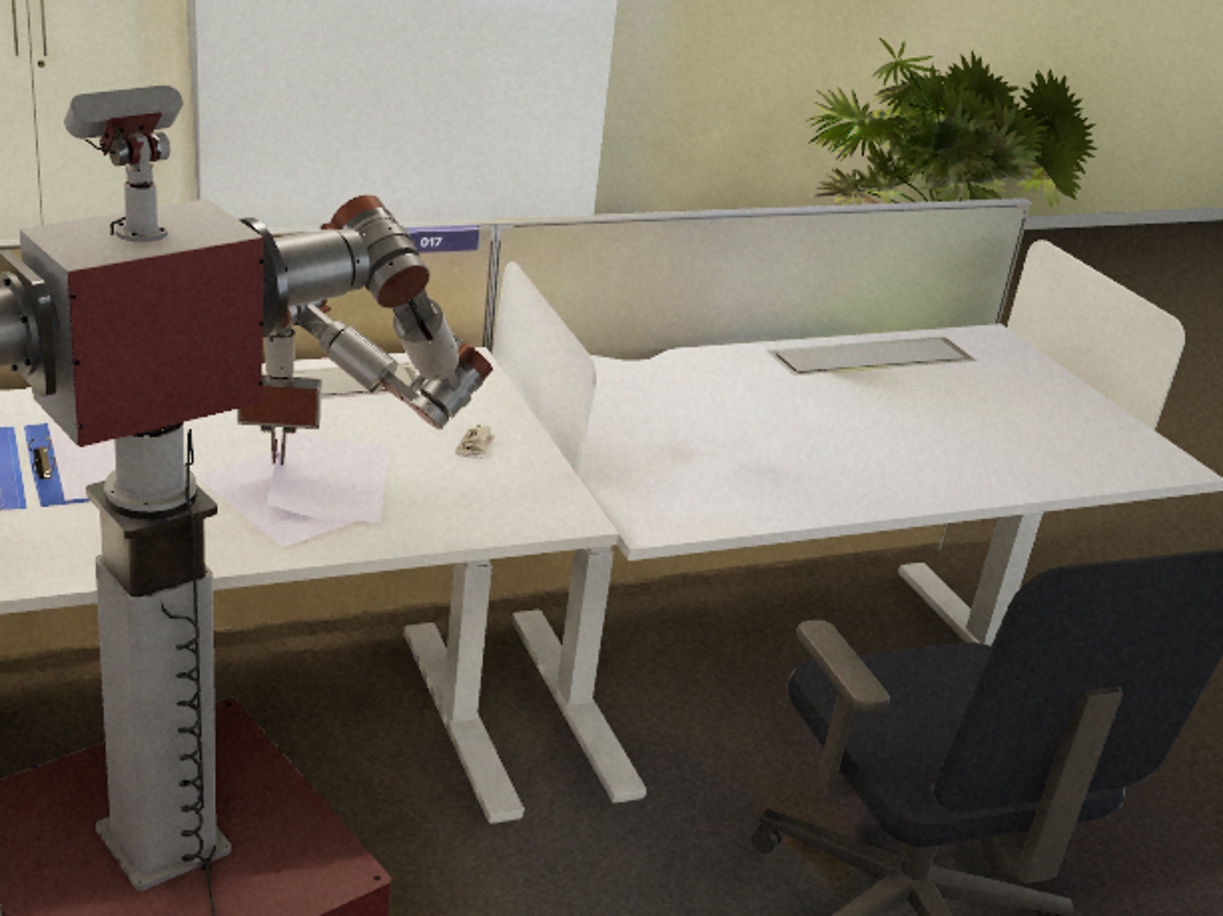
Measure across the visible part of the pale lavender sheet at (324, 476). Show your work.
Real span ≈ 21.2 cm
Edge pixels: (273, 469), (384, 486)
Span in the image = √((384 − 273)² + (486 − 469)²) = 112 px
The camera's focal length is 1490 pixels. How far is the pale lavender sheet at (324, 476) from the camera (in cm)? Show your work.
Depth = focal length × real span ÷ span in the image = 1490 × 21.2 ÷ 112 = 282.0 cm
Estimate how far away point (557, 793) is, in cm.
319.9
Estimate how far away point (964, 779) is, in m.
2.38
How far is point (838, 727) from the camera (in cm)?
257.6
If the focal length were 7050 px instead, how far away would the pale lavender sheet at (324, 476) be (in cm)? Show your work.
Depth = focal length × real span ÷ span in the image = 7050 × 21.2 ÷ 112 = 1334.5 cm
